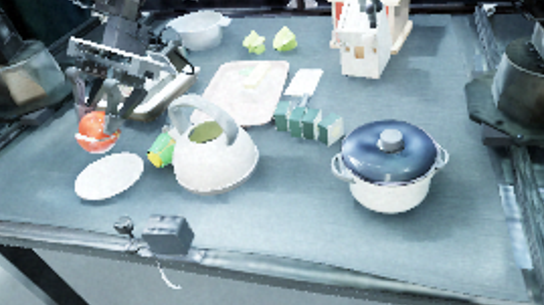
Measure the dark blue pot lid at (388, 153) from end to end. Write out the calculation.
Physical size: about 12.1 cm
Edges: (339, 153), (438, 153)
Apparent size = 438 - 339 = 99 px
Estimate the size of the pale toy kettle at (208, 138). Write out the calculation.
Physical size: about 13.6 cm
Edges: (196, 95), (224, 191)
Apparent size = sqrt((224 - 196)^2 + (191 - 95)^2) = 100 px
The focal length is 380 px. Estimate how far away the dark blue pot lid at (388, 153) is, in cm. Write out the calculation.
Depth = focal length * physical size / apparent size = 380 * 12.1 / 99 = 46.4 cm
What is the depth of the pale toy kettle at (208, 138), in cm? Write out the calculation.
Depth = focal length * physical size / apparent size = 380 * 13.6 / 100 = 51.7 cm
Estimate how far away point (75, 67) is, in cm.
53.3
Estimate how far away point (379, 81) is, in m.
0.72
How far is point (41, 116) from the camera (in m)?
0.70
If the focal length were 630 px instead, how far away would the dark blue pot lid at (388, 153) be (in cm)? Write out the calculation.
Depth = focal length * physical size / apparent size = 630 * 12.1 / 99 = 77.0 cm
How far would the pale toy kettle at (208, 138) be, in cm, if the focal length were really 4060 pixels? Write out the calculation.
Depth = focal length * physical size / apparent size = 4060 * 13.6 / 100 = 552.2 cm
